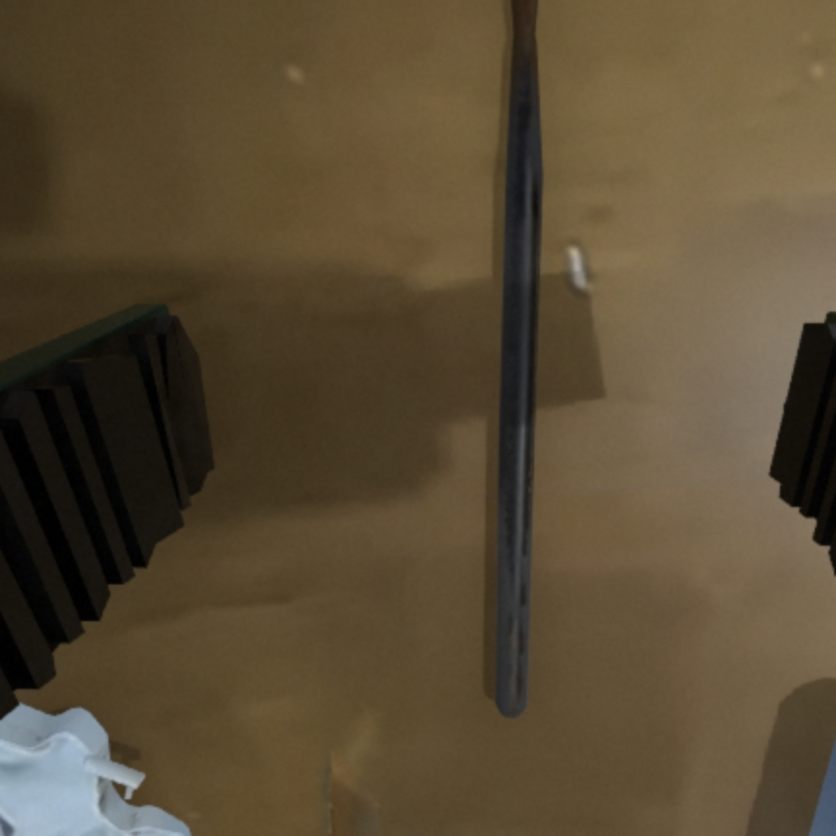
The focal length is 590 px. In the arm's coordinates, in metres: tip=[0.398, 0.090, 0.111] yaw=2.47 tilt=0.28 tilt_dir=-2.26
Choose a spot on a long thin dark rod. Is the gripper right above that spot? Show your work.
Long thin dark rod: pixel (509, 517)
Where the gripper would land: (499, 368)
Offset right in the image ~ 0.002 m
Offset up in the image ~ -0.029 m
Image right, in the arm's axes = (cos(yaw), sin(yaw)) = (cos(2.47), sin(2.47)) = (-0.783, 0.622)
Image up, in the arm's axes = (-sin(yaw), cos(yaw)) = (-0.622, -0.783)
Move = offset right * image right + offset up * image up = 0.002 * (-0.783, 0.622) + (-0.029) * (-0.622, -0.783) = (0.016, 0.024) m
Target = tip + move = (0.398, 0.090) + (0.016, 0.024) = (0.414, 0.114) m
Length of the move = sqrt(0.016**2 + 0.024**2) = 0.029 m
Lined up (within 0.02 m)? 0.029 >= 0.02, so no
